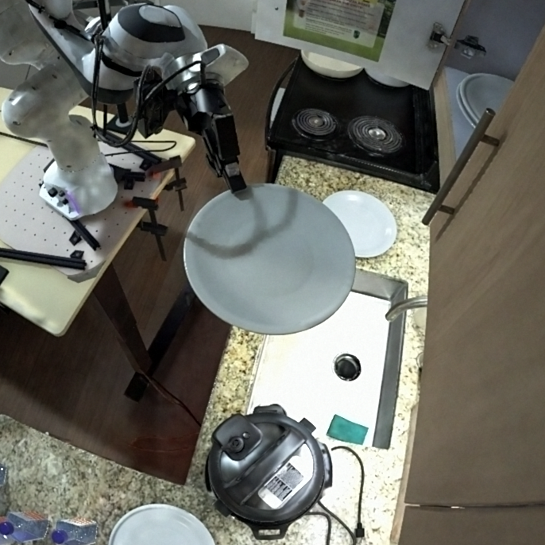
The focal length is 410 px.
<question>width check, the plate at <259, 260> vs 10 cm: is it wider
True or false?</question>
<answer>True</answer>
